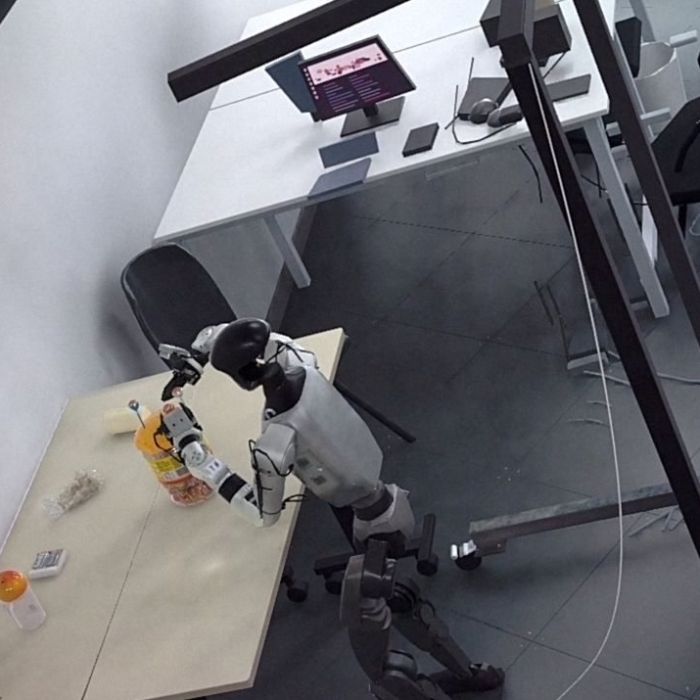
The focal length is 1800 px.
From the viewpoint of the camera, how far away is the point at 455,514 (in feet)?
16.827

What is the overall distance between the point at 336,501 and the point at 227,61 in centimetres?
103.5

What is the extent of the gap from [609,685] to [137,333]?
1.845 meters

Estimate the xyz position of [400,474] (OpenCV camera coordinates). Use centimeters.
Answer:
(15.3, 37.3, 539.1)

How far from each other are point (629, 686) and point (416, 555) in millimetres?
814

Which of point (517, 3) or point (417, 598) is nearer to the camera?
point (517, 3)

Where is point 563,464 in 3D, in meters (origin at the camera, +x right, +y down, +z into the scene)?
(0.608, 0.326, 5.116)

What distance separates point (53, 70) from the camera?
5.273 meters

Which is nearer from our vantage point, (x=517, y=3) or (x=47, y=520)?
(x=517, y=3)

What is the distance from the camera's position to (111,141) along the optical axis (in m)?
5.518

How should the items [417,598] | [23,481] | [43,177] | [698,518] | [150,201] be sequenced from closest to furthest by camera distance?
[698,518]
[417,598]
[23,481]
[43,177]
[150,201]

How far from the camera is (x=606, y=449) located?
5.092 metres

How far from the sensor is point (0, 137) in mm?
4894

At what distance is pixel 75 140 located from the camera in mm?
5302

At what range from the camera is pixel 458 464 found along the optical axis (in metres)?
5.315

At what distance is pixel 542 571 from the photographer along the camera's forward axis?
15.692 feet

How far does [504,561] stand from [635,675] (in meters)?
0.636
